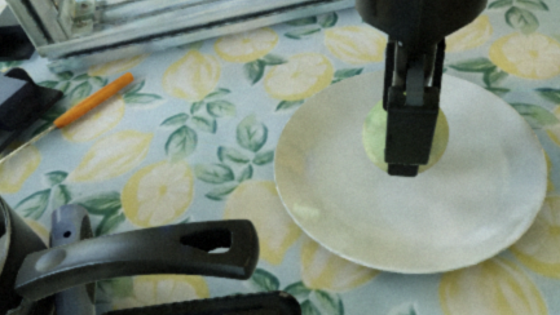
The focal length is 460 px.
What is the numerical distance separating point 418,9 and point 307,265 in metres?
0.21

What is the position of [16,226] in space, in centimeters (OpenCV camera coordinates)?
(-18.8, 5.0, 32.8)

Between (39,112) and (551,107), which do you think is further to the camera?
(39,112)

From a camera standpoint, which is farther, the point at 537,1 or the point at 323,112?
the point at 537,1

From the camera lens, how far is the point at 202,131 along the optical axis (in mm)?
479

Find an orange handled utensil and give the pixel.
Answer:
(83, 107)

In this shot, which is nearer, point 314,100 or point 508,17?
point 314,100

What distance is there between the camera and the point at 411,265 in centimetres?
32.4

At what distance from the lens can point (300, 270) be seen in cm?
36.1

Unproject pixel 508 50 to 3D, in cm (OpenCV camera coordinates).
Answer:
(24.4, -11.3, 49.8)

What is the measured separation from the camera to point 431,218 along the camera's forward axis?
36.5cm

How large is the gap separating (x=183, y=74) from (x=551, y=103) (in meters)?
0.39

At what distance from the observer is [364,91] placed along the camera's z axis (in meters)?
0.46

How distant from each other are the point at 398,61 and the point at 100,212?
0.30 m

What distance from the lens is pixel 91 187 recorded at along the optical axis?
1.467 ft

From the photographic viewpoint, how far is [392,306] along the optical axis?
0.33 meters

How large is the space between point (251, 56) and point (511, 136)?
0.30 metres

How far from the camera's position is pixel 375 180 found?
0.40m
